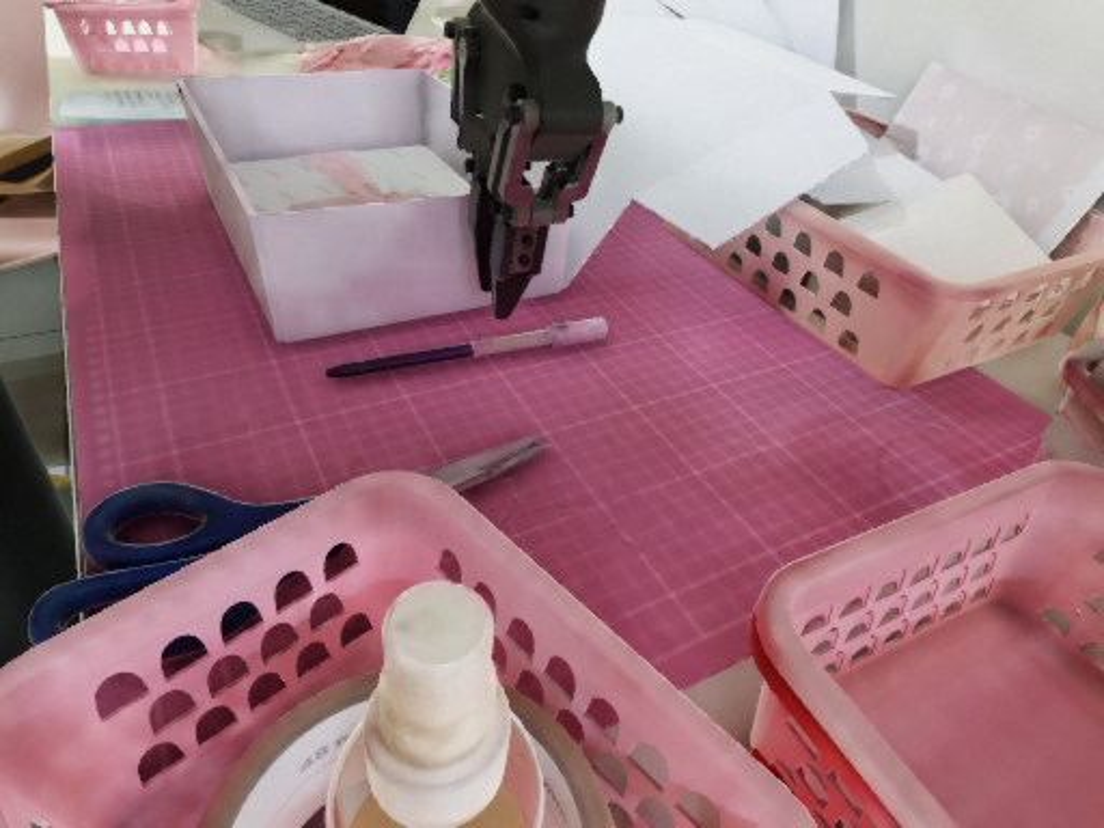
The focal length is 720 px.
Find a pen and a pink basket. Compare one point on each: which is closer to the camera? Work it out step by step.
Pen: pixel (425, 359), depth ≈ 36.2 cm
Pink basket: pixel (785, 747), depth ≈ 20.1 cm
Comparison: 20.1 < 36.2
Closer: pink basket
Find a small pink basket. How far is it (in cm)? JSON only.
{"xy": [169, 61], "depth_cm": 72.6}
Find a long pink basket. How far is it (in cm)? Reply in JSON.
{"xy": [898, 339], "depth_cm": 37.1}
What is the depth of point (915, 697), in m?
0.241
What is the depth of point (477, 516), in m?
0.205
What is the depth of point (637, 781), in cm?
18.3
